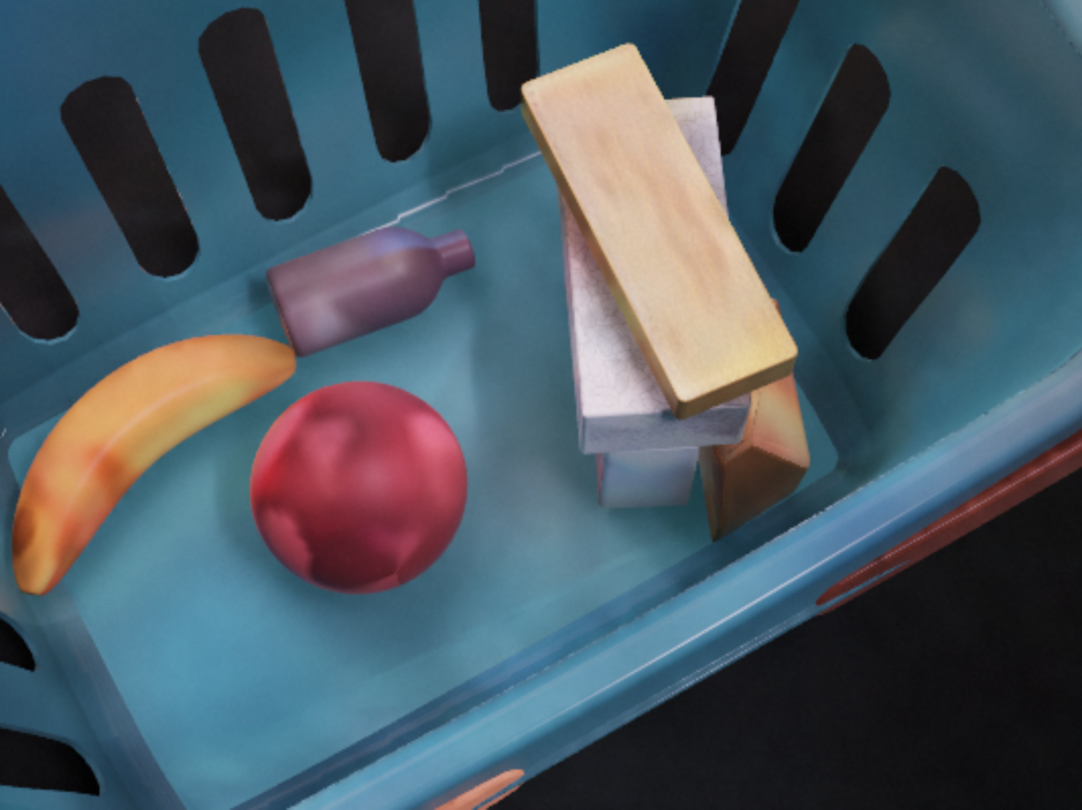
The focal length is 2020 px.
Question: Whats the length of the toy bottle
Answer: around 46 millimeters

Question: I'd like to know the width of the yellow rectangular block at pixel [687, 242].
Answer: 27 millimeters, roughly.

Question: Could a parallel gripper set to 11 millimeters close around the toy bottle?
Answer: nope

